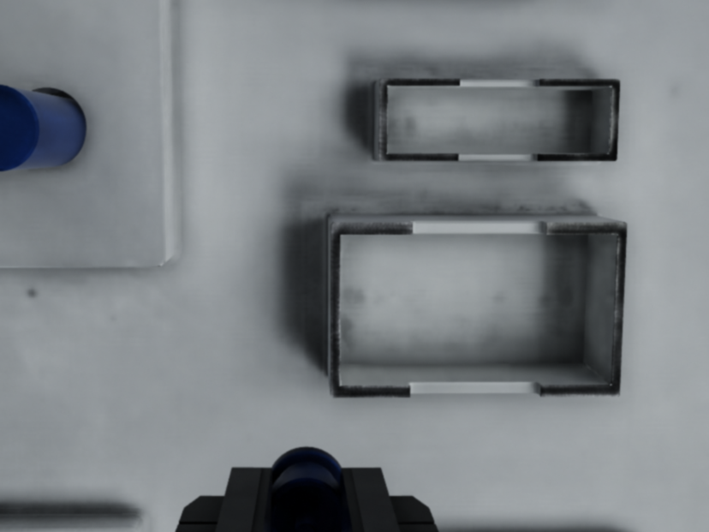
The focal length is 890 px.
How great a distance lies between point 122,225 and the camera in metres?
0.199

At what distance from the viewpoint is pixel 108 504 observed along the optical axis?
8.73 inches

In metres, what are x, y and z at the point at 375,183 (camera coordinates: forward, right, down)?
(0.215, 0.005, -0.020)

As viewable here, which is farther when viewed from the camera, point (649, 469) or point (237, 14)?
point (649, 469)

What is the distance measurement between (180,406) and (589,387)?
98 millimetres

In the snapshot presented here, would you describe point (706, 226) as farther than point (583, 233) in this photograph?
Yes

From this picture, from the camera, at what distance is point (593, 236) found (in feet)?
0.707

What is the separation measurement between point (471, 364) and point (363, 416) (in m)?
0.030

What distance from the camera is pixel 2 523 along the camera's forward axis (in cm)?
21.5

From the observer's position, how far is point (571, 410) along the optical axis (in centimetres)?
22.5

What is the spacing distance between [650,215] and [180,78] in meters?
0.118

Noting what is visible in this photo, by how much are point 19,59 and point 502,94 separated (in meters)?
0.111

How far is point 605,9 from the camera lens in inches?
8.37

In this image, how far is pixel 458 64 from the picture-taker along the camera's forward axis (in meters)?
0.212

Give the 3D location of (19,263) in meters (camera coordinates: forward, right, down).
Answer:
(0.199, -0.076, -0.001)

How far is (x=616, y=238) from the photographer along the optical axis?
200 mm
